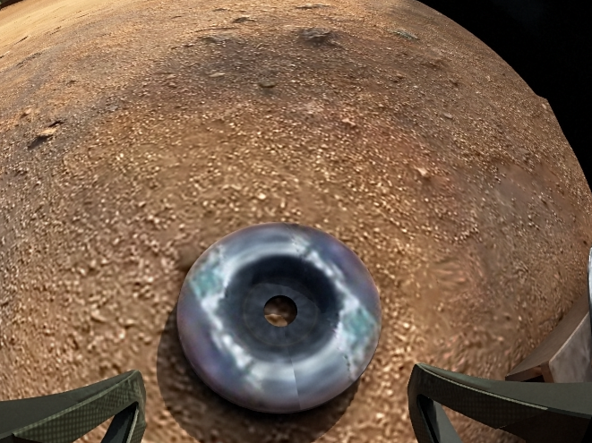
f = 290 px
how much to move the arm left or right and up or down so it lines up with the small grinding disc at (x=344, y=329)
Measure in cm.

3.1 cm right and 0.6 cm up

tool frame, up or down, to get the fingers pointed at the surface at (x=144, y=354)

down

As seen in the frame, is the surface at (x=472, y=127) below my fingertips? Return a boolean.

false

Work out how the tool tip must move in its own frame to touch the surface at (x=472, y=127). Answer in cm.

21.9 cm right, 13.0 cm up and 16.7 cm forward

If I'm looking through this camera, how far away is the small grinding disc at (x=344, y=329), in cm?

11.3 cm

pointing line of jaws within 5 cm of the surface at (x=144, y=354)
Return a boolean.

false

